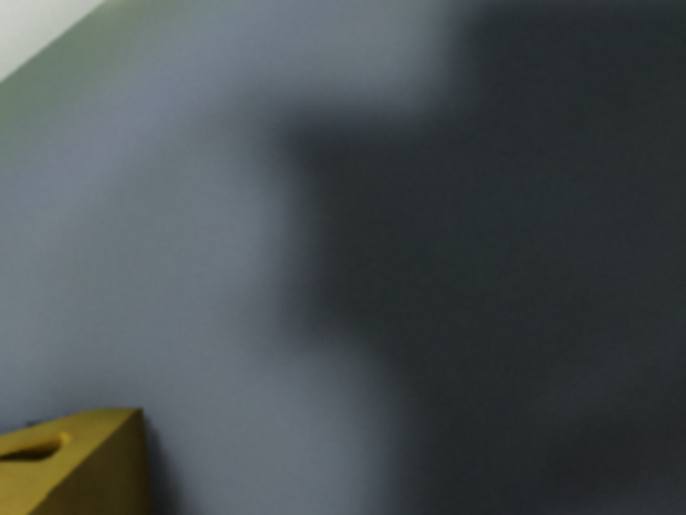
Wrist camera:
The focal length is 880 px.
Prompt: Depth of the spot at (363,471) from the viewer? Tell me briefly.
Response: It's roughly 98 mm from the lens.

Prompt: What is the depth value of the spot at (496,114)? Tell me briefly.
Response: 82 mm.

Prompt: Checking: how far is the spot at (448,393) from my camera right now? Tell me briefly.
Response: Looks like 93 mm.

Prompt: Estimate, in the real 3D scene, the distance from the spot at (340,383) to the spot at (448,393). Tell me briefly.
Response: Estimated: 11 mm.

